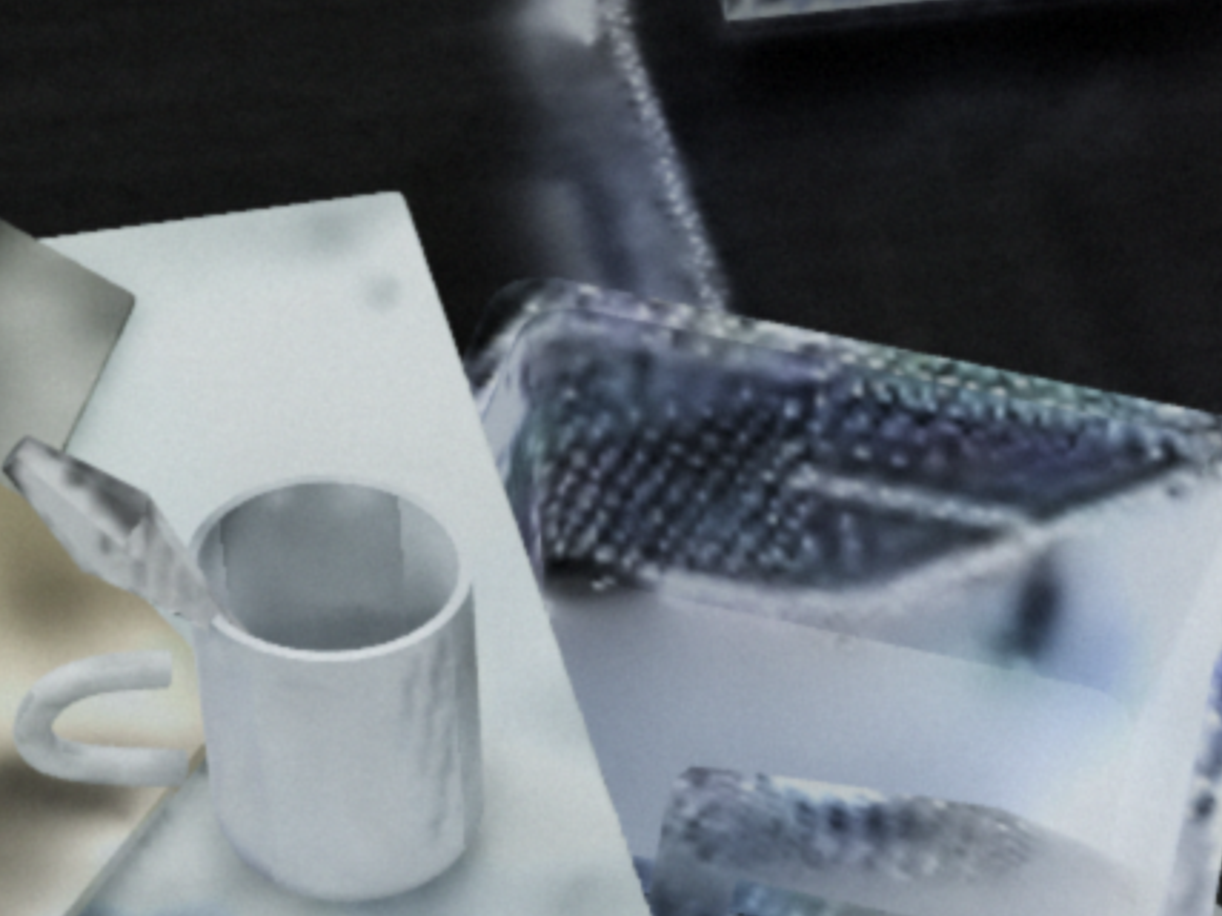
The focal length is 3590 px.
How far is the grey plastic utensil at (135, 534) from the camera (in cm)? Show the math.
Real size ≈ 2.1 cm
Edges: (111, 583), (152, 501)
Size in pixels = sqrt((152 - 111)^2 + (583 - 501)^2) = 92 px
Distance from the camera = focal length * real size / size in pixels = 3590 * 2.1 / 92 = 81.9 cm
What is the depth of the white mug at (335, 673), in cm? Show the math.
Real size ≈ 10.5 cm
Edges: (324, 475), (348, 901)
Size in pixels = sqrt((348 - 324)^2 + (901 - 475)^2) = 427 px
Distance from the camera = focal length * real size / size in pixels = 3590 * 10.5 / 427 = 88.3 cm
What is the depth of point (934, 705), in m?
1.677
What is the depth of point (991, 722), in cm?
167.3
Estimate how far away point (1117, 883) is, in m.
1.496
